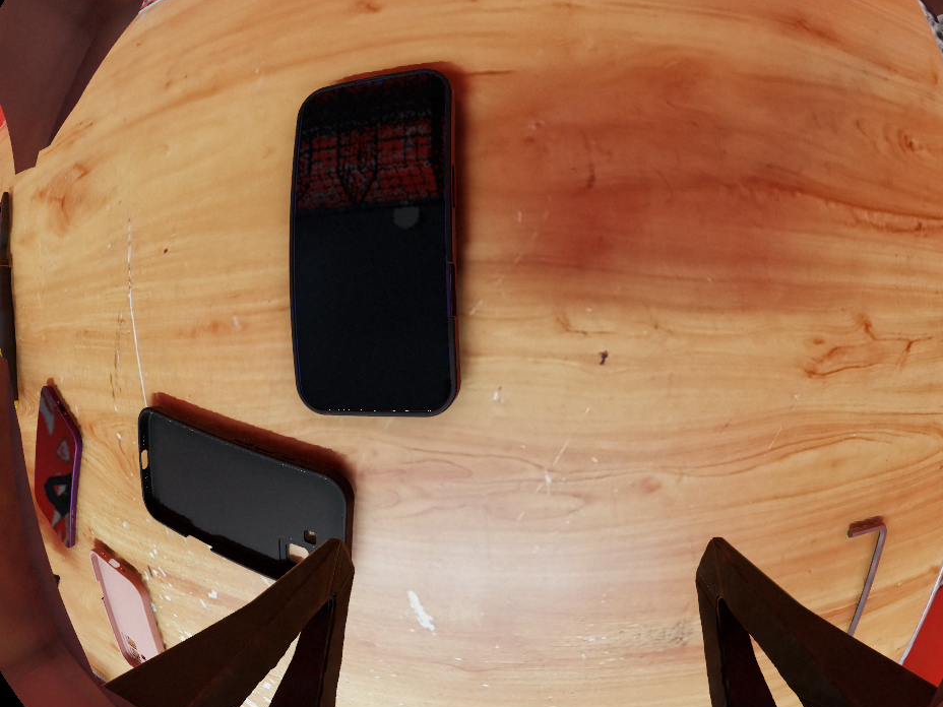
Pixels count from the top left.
> How much does the wrist need to advance for the fingertips to be even with the hex key (inches)?
About 2.0in
> What's the move from fingertips to the pink phone case at x=130, y=615, per gripper axis (inches)?
13.4in to the left / 8.3in down / 0.7in forward
> Tell me whether the hex key is left or right of the end effector.
Right
> distance left right from fingers to the black phone at x=56, y=463 (inches)?
15.0in to the left
